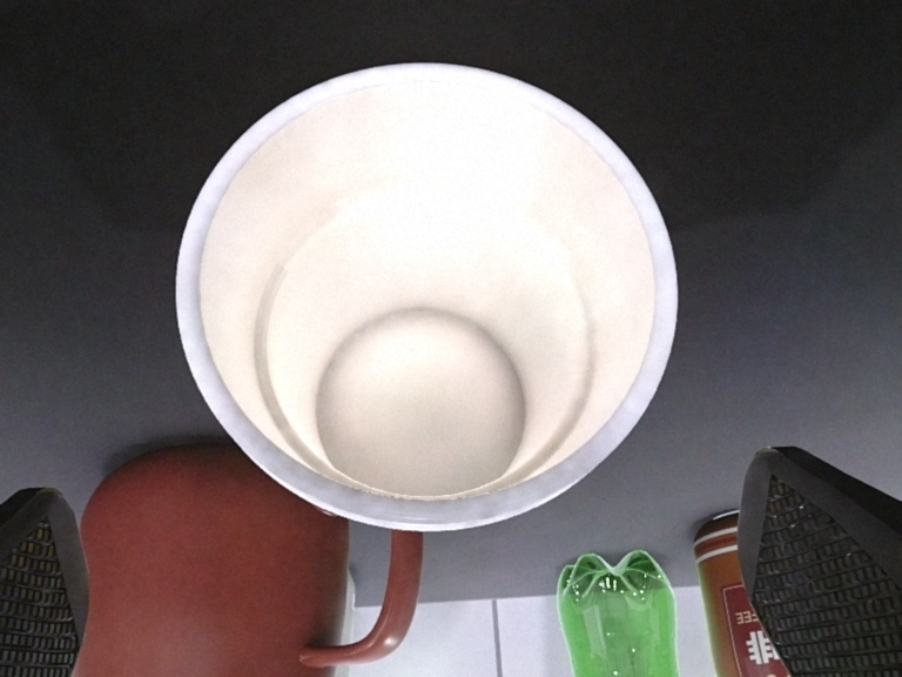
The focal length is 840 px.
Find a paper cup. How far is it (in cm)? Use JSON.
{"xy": [449, 314], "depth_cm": 20.6}
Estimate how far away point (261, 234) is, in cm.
14.5
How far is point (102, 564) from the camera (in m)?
0.256
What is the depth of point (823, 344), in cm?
24.1
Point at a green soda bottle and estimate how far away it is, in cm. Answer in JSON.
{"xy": [619, 636], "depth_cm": 42.4}
